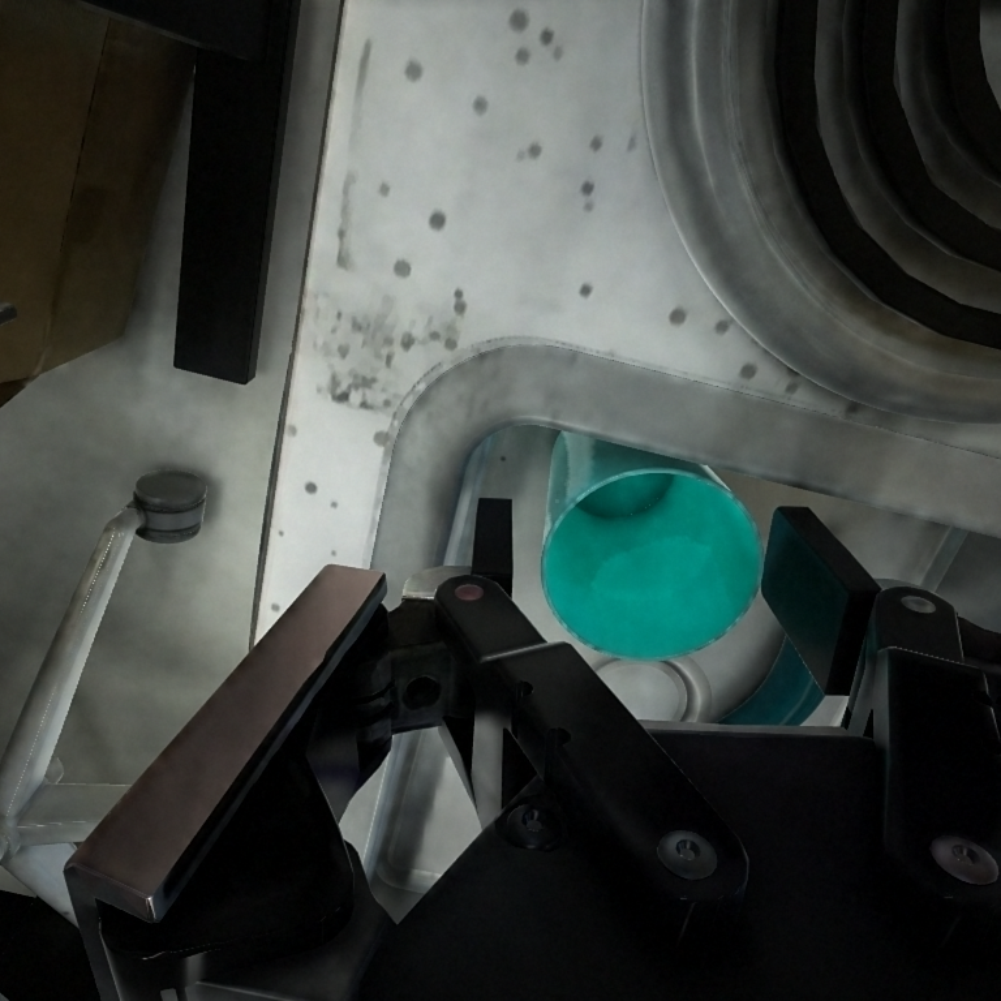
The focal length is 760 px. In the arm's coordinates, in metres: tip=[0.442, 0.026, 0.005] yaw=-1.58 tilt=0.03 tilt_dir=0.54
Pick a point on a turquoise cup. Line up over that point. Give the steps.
Turquoise cup: pixel (605, 576)
Where the gripper would land: (607, 437)
Offset right in the picture ≈ -0.002 m
Offset up in the picture ≈ -0.028 m
Picture right, in the arm's axes = (cos(yaw), sin(yaw)) = (cos(-1.58), sin(-1.58)) = (-0.009, -1.000)
Picture up, in the arm's axes = (-sin(yaw), cos(yaw)) = (1.000, -0.009)
Move = offset right × picture right + offset up × picture up = -0.002 × (-0.009, -1.000) + (-0.028) × (1.000, -0.009) = (-0.028, 0.002) m
Target = tip + move = (0.442, 0.026) + (-0.028, 0.002) = (0.414, 0.028) m
Length of the move = √((-0.028)² + 0.002²) = 0.028 m
Lined up before moving (within 0.02 m)? 0.028 ≥ 0.02, so no
